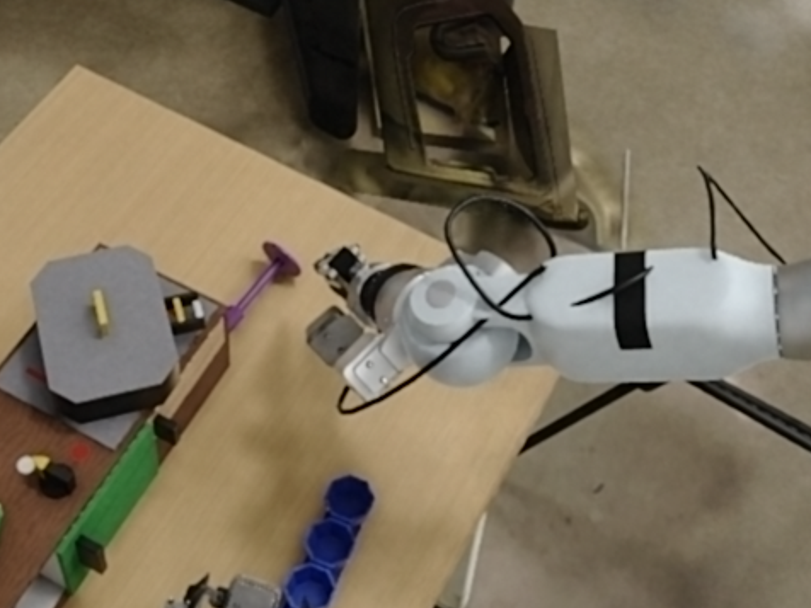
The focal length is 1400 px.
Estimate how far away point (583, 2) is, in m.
2.831
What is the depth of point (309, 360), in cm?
144.3
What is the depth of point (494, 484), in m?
1.363
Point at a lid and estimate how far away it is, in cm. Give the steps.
Pixel: (84, 344)
Edges: (39, 337), (164, 308)
Span in pixels = √((164 - 39)² + (337 - 308)²) = 128 px
Real span ≈ 11.6 cm
Distance from the camera = focal length · real span / span in pixels = 1400 · 11.6 / 128 = 126.9 cm
